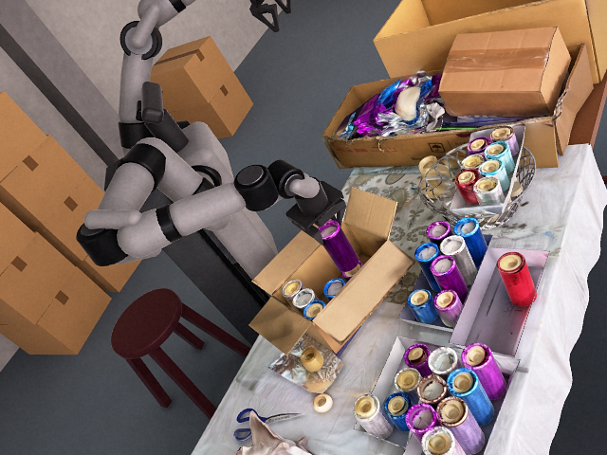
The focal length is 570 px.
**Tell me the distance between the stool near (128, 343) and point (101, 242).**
~1330 mm.

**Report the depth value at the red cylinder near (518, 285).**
~1066 mm.

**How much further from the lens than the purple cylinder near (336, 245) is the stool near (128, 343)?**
~1044 mm.

